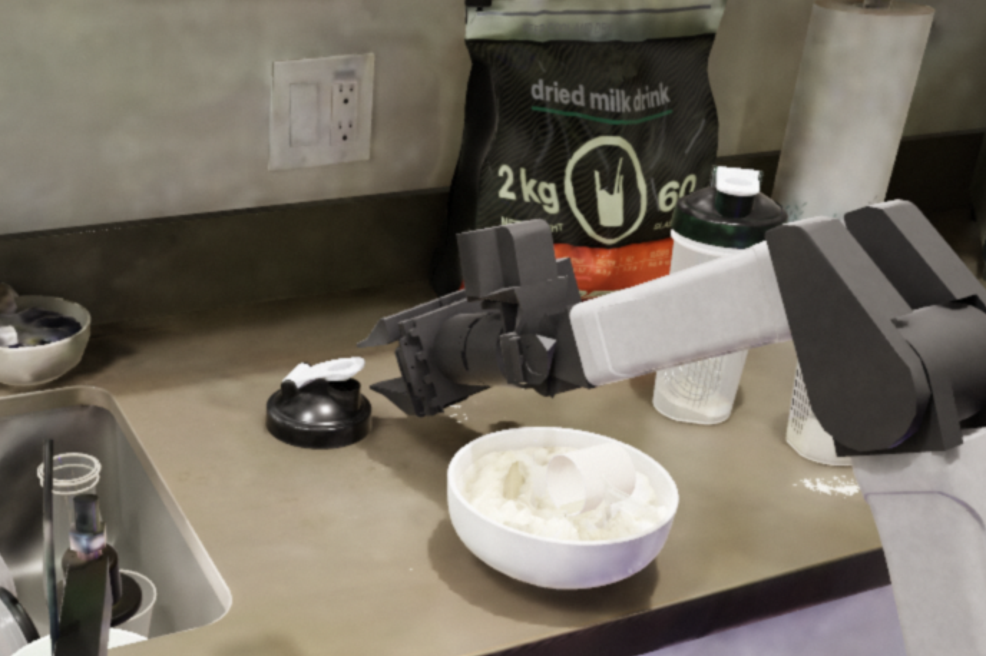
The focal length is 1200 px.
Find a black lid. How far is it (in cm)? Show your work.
Position in the image: (321, 406)
Endpoints: (266, 411), (368, 400)
Apparent span = √((368 − 266)² + (411 − 400)²) = 103 px
True span ≈ 9.4 cm
Depth = focal length × true span / apparent span = 1200 × 9.4 / 103 = 109.5 cm
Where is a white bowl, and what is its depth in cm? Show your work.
Position in the image: (528, 557)
Endpoints: (448, 507), (676, 507)
Apparent span = 676 − 448 = 228 px
True span ≈ 16.2 cm
Depth = focal length × true span / apparent span = 1200 × 16.2 / 228 = 85.3 cm
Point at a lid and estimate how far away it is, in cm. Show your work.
Position in the image: (725, 214)
Endpoints: (676, 201), (787, 214)
Apparent span = √((787 − 676)² + (214 − 201)²) = 112 px
True span ≈ 9.2 cm
Depth = focal length × true span / apparent span = 1200 × 9.2 / 112 = 98.6 cm
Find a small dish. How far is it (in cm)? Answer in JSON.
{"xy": [35, 357], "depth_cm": 109.9}
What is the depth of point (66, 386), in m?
1.14
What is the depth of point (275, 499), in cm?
97.3
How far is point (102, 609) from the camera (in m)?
0.55
